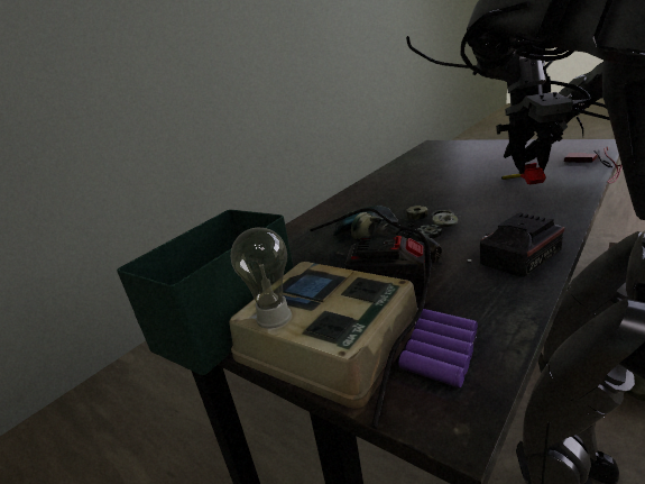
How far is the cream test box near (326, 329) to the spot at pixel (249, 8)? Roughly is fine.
210 cm
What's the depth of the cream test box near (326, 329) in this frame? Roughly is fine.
43 cm
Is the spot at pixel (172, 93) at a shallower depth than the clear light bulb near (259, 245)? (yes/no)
no
